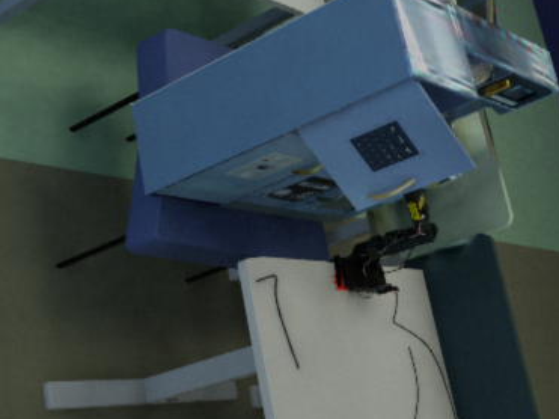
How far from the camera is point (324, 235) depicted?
3.20 meters

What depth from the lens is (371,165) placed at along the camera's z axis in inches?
92.79

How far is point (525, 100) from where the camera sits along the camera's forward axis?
111.87 inches

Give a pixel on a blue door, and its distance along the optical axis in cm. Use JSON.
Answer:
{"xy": [293, 149], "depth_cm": 247.8}

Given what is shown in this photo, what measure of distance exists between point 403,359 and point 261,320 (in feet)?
1.84

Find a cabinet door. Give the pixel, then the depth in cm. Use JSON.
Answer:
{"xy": [410, 130], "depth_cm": 226.9}

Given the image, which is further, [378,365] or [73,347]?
[73,347]

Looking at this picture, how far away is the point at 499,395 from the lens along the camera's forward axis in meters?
2.83

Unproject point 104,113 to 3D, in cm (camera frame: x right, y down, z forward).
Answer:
(-50.4, -27.5, 308.0)

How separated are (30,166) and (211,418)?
93.4 centimetres

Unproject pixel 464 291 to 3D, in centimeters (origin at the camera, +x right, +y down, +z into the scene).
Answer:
(49.7, 22.0, 291.4)

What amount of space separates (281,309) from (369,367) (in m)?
0.34

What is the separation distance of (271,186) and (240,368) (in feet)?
1.64

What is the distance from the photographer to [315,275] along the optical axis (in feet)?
8.46

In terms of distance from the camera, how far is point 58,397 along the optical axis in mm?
2792

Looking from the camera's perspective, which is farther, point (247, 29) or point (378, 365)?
point (247, 29)

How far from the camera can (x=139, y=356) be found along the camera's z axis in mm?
3102

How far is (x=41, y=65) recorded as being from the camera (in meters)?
3.15

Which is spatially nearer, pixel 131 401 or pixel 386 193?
pixel 386 193
